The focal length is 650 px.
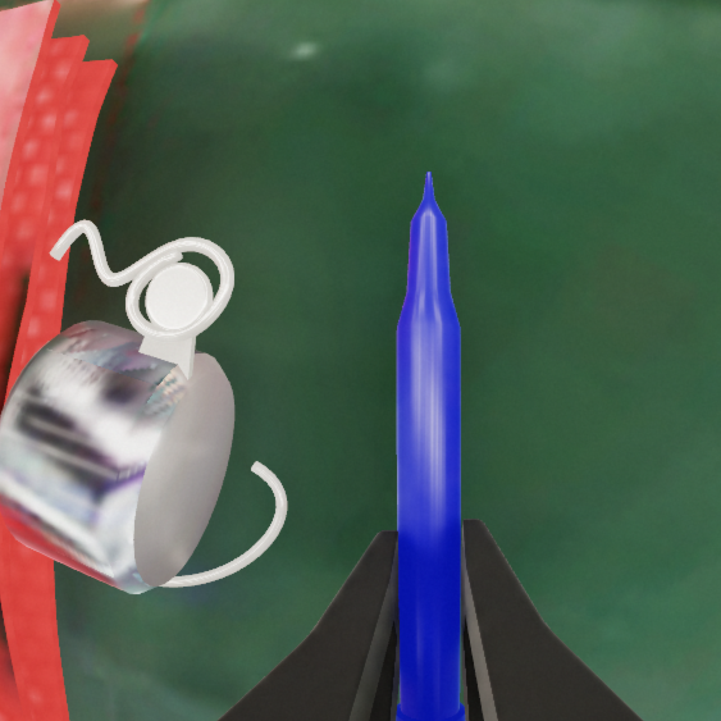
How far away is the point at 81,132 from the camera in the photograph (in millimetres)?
134

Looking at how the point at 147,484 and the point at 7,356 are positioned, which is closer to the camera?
the point at 147,484

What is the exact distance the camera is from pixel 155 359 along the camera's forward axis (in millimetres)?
98

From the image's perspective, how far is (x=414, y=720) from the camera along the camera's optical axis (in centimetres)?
9.6

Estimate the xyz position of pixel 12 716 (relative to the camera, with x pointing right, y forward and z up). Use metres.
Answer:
(-0.077, 0.110, -0.073)

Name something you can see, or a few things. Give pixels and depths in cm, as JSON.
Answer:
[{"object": "blue marker pen", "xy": [438, 672], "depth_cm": 9.6}, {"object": "silver metal cylinder", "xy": [83, 469], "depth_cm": 8.7}]

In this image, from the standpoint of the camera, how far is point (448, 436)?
0.327 feet

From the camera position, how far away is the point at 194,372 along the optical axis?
10.0cm

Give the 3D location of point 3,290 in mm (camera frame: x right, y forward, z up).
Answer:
(-73, 119, 15)

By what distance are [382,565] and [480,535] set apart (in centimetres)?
1.5

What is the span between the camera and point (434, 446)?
9.9 cm

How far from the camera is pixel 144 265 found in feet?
0.316

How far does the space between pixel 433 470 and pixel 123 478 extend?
0.047m

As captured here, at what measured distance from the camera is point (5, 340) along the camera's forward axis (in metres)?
0.116

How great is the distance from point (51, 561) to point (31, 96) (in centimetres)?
9.9

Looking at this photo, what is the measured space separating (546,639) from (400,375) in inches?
2.00
